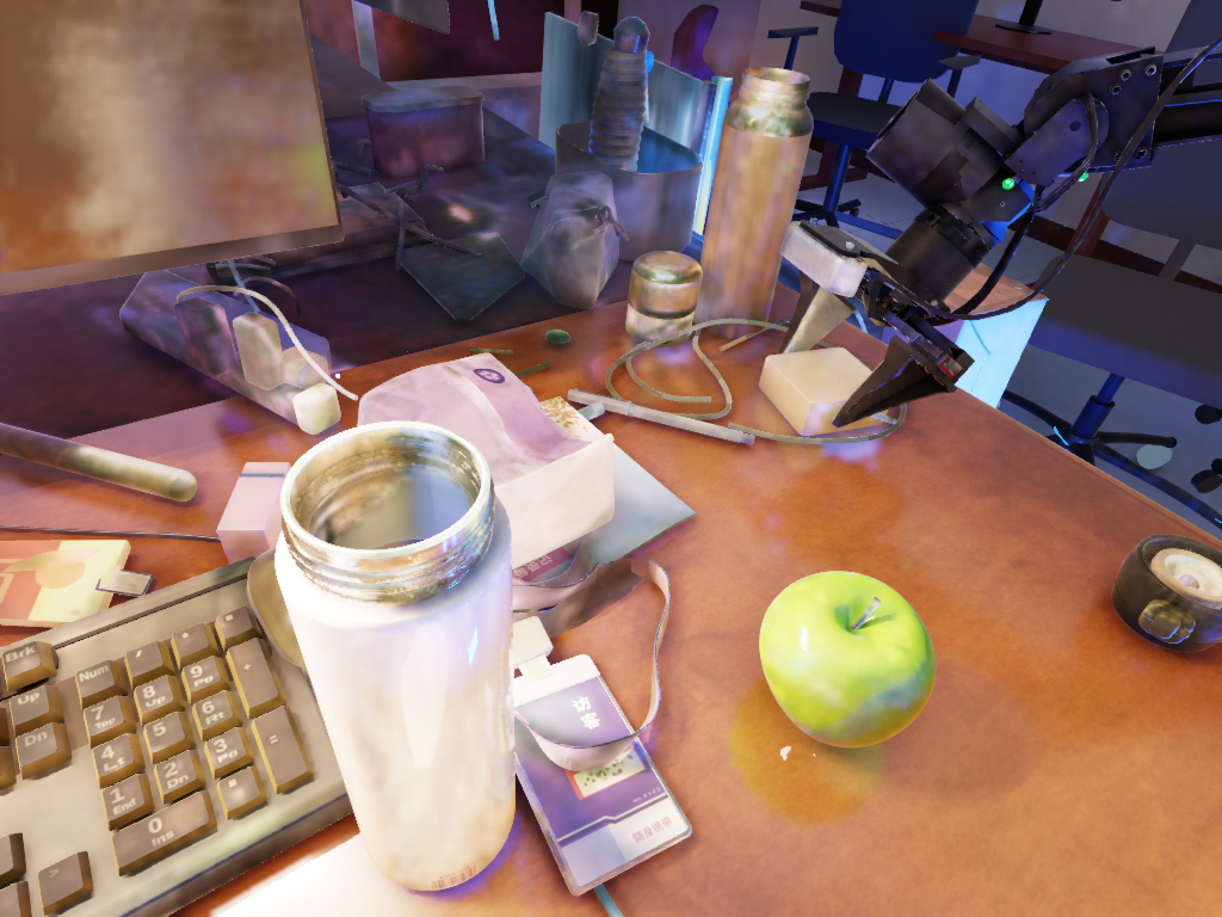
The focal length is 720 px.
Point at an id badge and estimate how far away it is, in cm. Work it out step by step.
Location: (615, 831)
Edges: (534, 813), (646, 752)
Span in the image = √((646 − 534)² + (813 − 752)²) = 128 px
Physical span ≈ 5.9 cm
Distance from the camera = focal length × physical span ÷ span in the image = 720 × 5.9 ÷ 128 = 33.2 cm
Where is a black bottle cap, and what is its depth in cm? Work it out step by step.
Location: (1174, 616)
Edges: (1166, 534), (1166, 648)
Span in the image = 648 − 534 = 114 px
Physical span ≈ 6.8 cm
Distance from the camera = focal length × physical span ÷ span in the image = 720 × 6.8 ÷ 114 = 42.9 cm
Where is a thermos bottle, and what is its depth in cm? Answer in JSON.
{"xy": [401, 616], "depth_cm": 18.2}
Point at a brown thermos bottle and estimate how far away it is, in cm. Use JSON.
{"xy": [771, 121], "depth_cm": 54.5}
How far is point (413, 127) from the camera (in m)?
0.895
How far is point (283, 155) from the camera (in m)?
0.420
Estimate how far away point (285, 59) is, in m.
0.394
